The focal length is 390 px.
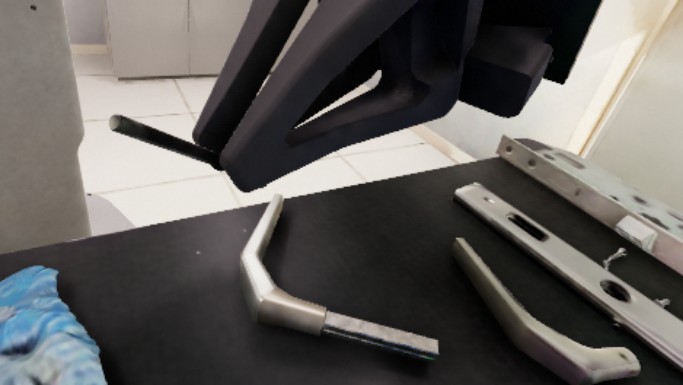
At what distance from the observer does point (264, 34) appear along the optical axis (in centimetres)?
8.6

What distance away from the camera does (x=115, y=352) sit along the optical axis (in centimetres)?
16.6

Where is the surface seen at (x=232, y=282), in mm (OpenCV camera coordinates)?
(-59, 46, 207)

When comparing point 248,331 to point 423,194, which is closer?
point 248,331

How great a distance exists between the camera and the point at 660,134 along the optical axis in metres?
0.858

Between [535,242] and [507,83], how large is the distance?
18.9cm

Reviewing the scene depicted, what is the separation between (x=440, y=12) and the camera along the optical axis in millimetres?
103

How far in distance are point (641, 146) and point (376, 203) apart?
85.9cm

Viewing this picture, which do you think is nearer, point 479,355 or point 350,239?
point 479,355

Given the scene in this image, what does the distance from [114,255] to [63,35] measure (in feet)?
0.710

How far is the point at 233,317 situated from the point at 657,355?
220 mm

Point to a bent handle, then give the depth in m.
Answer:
(571,369), 0.196 m

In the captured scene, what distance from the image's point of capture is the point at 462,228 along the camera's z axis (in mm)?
285

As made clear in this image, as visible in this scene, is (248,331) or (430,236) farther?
(430,236)

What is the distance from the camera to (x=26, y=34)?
272 mm

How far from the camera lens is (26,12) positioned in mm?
264

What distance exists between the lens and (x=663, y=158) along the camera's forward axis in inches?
34.72

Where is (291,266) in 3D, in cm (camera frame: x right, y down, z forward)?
(-3.0, 4.0, 22.4)
